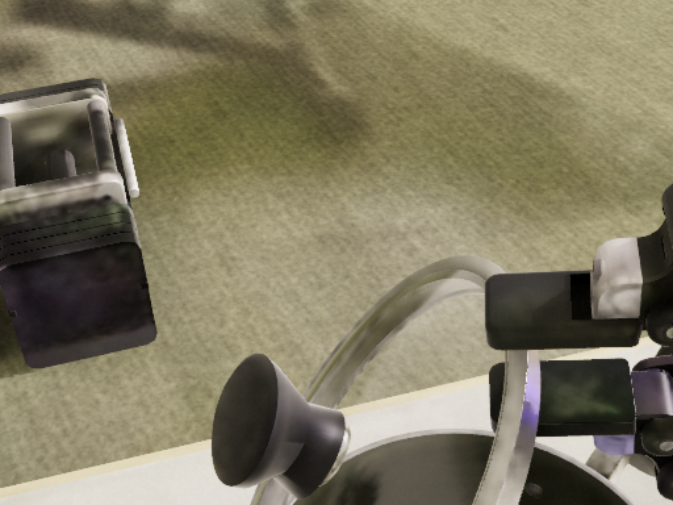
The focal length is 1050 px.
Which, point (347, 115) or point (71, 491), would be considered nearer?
point (71, 491)

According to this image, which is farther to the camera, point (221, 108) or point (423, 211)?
point (221, 108)

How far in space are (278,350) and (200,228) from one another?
9.38 inches

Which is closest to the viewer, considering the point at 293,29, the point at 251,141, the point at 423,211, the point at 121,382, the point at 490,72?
the point at 121,382

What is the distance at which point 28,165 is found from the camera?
4.128 feet

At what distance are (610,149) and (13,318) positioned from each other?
798mm

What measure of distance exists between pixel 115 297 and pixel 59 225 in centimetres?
9.5

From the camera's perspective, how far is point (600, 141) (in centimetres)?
142.6

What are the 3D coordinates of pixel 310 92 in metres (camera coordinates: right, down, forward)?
(-0.038, -0.234, 1.543)

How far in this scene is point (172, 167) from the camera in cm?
141.6

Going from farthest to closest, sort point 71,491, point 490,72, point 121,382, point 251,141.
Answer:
point 490,72 > point 251,141 > point 121,382 > point 71,491

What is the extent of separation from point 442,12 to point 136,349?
0.835m

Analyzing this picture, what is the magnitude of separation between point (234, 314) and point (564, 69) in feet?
2.226

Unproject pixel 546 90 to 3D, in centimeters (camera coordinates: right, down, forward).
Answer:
(30.3, -23.5, 152.6)

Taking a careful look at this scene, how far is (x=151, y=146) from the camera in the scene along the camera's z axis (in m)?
1.454

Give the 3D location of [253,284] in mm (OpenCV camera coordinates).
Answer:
(-98, 38, 1236)

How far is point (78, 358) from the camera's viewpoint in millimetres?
1152

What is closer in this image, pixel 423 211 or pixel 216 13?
pixel 423 211

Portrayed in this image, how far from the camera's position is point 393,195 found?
1354mm

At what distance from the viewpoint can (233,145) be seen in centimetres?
145.0

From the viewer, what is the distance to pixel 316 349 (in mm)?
1154

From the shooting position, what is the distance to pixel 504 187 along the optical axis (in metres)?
1.358

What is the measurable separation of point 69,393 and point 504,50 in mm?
864
